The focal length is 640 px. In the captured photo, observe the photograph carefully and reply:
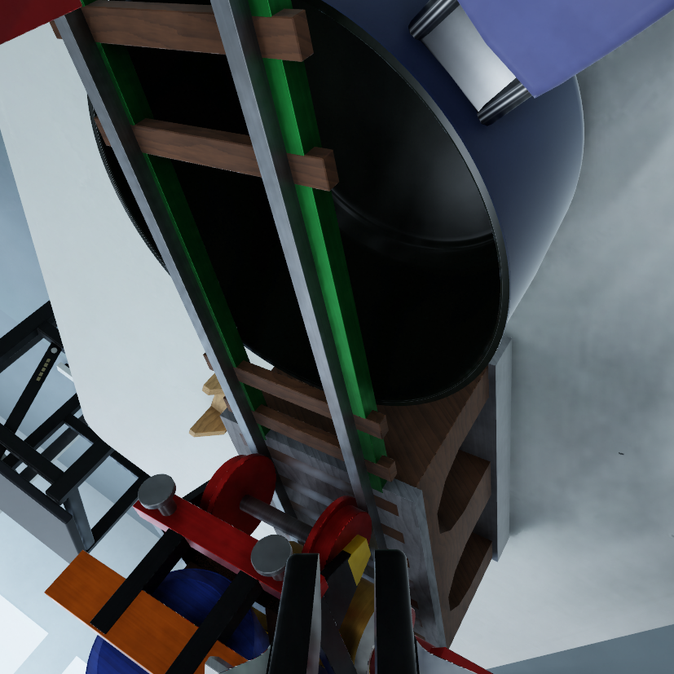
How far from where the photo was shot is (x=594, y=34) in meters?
0.119

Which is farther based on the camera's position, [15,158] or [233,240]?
[15,158]

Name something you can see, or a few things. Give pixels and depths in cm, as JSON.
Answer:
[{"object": "black table", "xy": [65, 532], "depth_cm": 140.7}]

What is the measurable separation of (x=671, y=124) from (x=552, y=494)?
0.852ft

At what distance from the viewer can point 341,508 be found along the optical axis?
280 millimetres

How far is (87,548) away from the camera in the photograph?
178.7 cm

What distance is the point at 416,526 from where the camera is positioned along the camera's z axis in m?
0.285

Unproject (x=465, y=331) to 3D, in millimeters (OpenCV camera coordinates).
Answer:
(52, -2, 257)

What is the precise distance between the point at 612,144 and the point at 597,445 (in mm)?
182

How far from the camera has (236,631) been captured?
247mm

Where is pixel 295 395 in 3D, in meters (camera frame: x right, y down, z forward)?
(-0.017, 0.024, 0.265)

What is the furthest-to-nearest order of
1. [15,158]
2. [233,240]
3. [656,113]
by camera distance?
1. [15,158]
2. [233,240]
3. [656,113]

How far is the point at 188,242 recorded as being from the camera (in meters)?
0.234

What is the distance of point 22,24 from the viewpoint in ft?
0.325

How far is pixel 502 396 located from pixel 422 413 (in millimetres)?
62

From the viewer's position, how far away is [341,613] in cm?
27.8

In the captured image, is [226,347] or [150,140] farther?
[226,347]

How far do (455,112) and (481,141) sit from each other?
0.011 meters
